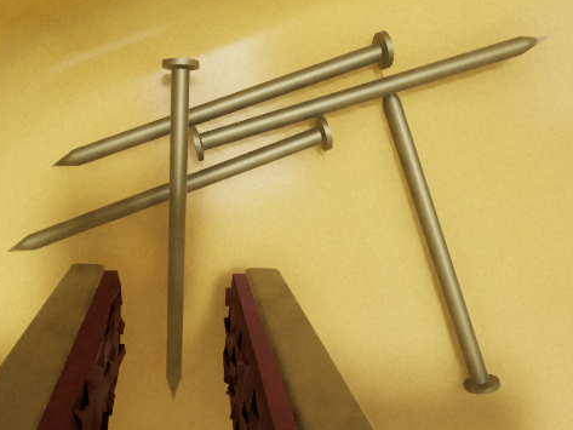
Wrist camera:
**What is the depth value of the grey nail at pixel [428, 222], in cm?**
8.9 cm

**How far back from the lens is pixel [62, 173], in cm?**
7.7 cm

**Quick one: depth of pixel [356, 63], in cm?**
8.5 cm

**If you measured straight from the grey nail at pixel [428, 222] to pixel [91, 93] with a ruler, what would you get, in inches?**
2.5 in

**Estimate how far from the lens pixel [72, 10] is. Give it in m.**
0.070 m

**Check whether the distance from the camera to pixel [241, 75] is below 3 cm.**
no

